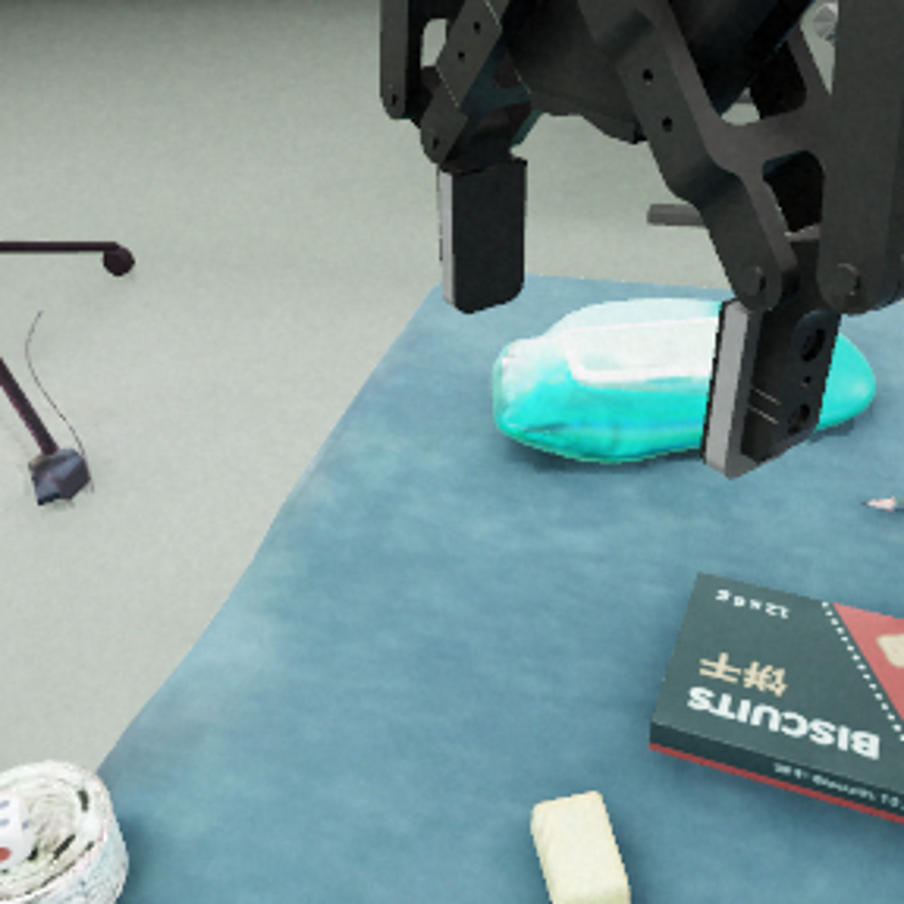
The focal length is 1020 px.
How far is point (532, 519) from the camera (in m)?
0.54
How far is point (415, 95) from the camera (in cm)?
25.1
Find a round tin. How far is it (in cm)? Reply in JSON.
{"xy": [108, 886], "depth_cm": 36.0}
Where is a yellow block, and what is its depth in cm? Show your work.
Location: (566, 871)
Endpoints: (543, 865), (614, 844)
Size in pixels = sqrt((614 - 543)^2 + (865 - 844)^2) = 74 px
True size ≈ 2.6 cm
Depth = focal length * true size / size in pixels = 1020 * 2.6 / 74 = 35.8 cm
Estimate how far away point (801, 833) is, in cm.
38.0
